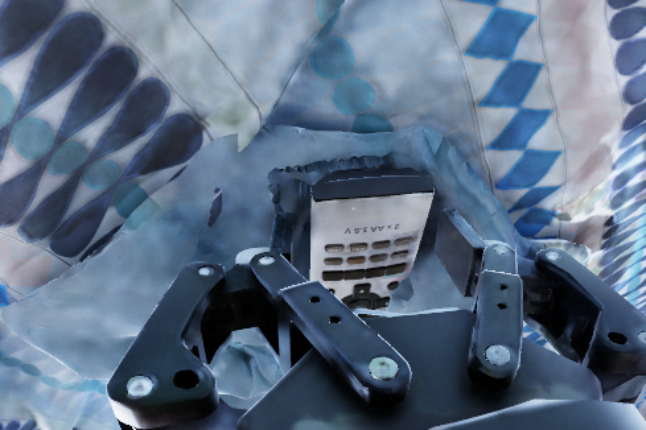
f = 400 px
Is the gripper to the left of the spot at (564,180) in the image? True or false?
true
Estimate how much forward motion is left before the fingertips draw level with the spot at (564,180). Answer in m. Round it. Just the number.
0.02
